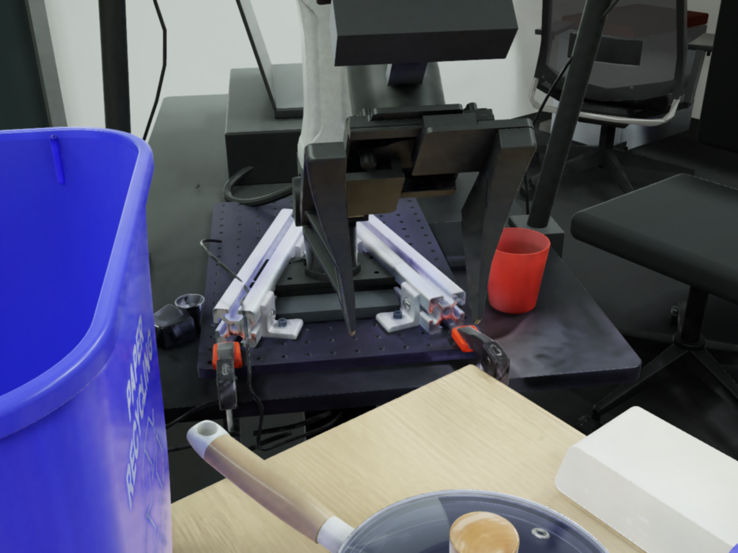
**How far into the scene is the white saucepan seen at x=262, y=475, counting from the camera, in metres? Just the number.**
0.527

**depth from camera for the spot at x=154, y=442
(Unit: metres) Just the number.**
0.435

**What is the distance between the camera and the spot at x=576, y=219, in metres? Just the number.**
1.841

